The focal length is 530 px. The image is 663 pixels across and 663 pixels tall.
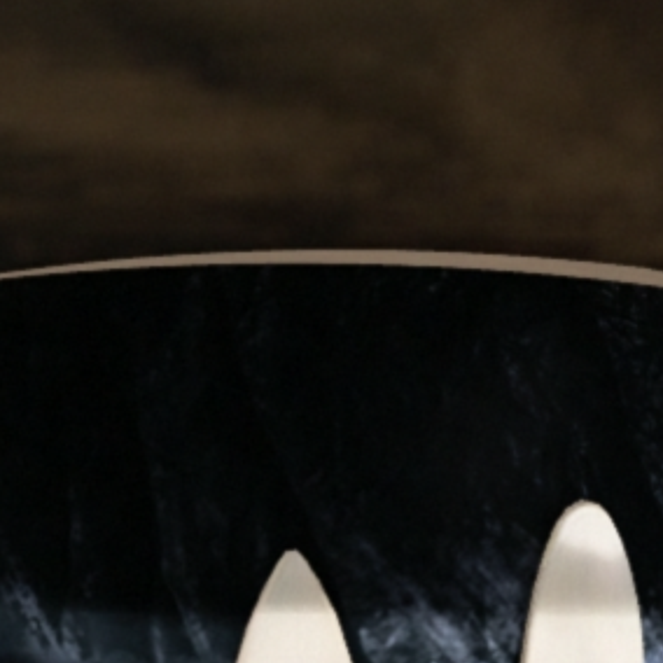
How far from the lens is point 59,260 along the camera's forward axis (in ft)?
0.426

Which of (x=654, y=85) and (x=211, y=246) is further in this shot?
(x=211, y=246)

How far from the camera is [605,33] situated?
0.138 ft

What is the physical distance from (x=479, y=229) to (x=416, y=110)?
0.056m

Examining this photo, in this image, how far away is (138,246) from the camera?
0.407ft

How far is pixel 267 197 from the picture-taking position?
3.79 inches

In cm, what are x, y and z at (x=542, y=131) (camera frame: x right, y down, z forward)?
(2.8, -2.8, 6.6)

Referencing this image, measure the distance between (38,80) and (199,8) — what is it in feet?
0.072

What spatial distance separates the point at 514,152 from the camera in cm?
7.3

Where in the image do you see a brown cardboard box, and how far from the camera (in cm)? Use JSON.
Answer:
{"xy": [629, 131], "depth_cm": 6.1}

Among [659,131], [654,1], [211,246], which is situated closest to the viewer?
[654,1]

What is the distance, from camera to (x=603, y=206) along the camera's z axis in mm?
91

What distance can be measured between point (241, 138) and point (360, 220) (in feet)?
0.144

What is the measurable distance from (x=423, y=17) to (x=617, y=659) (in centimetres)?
11.3

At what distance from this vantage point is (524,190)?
88mm

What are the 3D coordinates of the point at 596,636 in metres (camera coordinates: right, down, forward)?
(0.054, 0.059, 0.085)

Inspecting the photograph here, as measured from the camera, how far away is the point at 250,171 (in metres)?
0.084

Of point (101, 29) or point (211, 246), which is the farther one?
point (211, 246)
